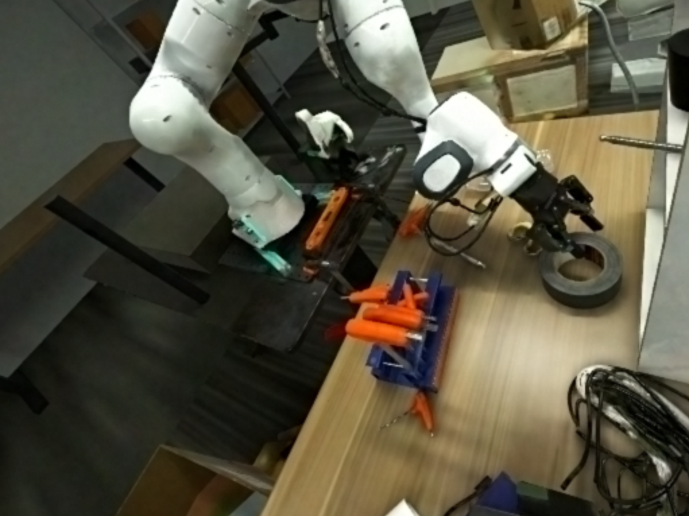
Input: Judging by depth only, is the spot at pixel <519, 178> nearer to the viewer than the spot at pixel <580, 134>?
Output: yep
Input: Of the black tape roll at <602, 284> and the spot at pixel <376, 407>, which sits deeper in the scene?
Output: the spot at pixel <376, 407>
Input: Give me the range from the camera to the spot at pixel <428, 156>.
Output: 21.9 in
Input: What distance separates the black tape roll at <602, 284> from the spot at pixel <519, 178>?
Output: 8.7 in
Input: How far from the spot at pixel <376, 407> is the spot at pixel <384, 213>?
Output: 18.2 in
